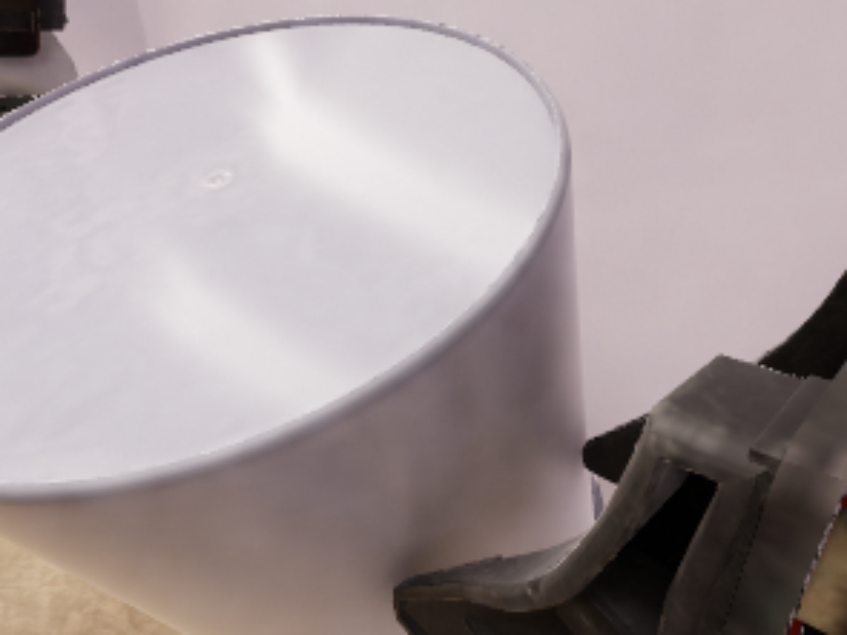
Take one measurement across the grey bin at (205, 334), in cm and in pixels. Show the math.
Actual size ≈ 19.3 cm
Opposite edges: (102, 591), (430, 23)
Apparent size = √((430 - 102)² + (591 - 23)²) = 656 px
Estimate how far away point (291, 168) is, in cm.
14.8
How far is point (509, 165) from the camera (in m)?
0.136
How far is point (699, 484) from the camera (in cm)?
6.8
